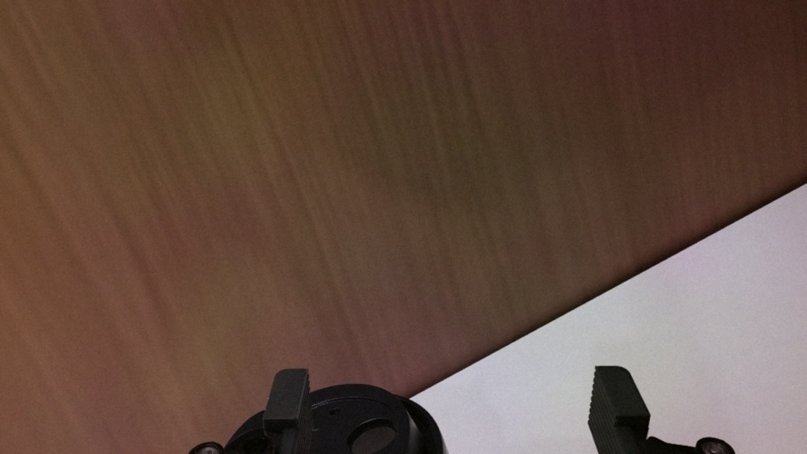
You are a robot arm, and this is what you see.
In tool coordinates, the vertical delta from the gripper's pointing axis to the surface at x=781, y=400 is 115 mm down.
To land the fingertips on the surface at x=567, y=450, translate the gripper 73 mm right, 145 mm down and 134 mm forward.
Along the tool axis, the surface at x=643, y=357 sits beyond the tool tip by 197 mm.
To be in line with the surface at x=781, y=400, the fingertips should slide 179 mm right.
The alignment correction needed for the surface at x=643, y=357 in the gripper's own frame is 131 mm right and 132 mm down.
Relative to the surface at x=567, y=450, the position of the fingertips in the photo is higher.
